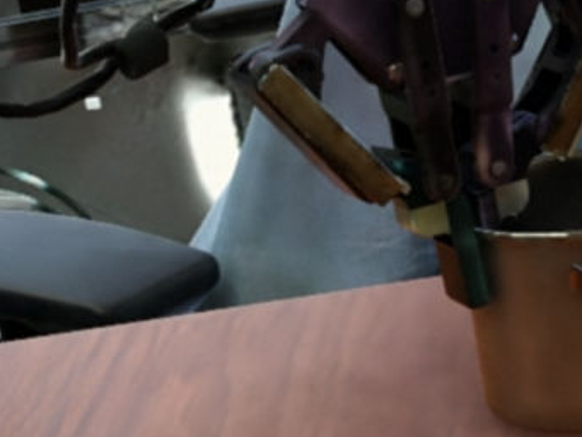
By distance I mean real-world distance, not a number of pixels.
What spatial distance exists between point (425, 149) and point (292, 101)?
0.154 feet

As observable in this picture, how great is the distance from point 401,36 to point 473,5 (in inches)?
0.99

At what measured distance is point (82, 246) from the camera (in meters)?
1.196

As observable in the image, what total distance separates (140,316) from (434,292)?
16.2 cm

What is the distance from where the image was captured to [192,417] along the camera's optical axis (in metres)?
0.947

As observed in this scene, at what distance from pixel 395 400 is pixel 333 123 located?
0.131m

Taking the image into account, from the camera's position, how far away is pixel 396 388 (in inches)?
36.87

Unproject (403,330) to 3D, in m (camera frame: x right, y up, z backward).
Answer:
(0.041, -0.041, -0.994)

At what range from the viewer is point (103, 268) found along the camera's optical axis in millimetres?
1169

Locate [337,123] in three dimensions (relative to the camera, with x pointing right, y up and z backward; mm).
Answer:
(14, 29, -834)

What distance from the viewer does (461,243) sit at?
33.81 inches

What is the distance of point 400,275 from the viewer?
3.861 feet

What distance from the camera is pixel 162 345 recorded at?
1.030m

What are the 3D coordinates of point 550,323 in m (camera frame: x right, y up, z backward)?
(0.081, -0.033, -0.853)

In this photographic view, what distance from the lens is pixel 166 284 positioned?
115.6 centimetres

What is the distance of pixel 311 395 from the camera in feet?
3.104
